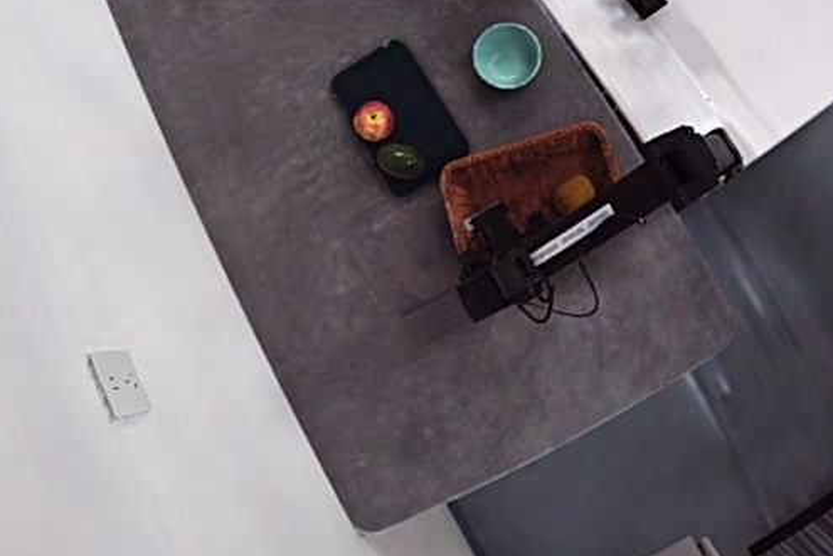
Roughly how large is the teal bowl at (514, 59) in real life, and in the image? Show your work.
Physical size ≈ 12.0 cm
Opposite edges: (473, 56), (540, 56)
Size in the image = 540 - 473 = 67 px
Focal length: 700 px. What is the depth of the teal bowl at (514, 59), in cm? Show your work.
Distance from the camera = focal length · physical size / size in the image = 700 · 12.0 / 67 = 125.4 cm
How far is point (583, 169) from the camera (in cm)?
116.2
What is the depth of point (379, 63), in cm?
131.2
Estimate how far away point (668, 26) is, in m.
1.156
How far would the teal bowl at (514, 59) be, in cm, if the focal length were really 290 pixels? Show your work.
Distance from the camera = focal length · physical size / size in the image = 290 · 12.0 / 67 = 51.9 cm
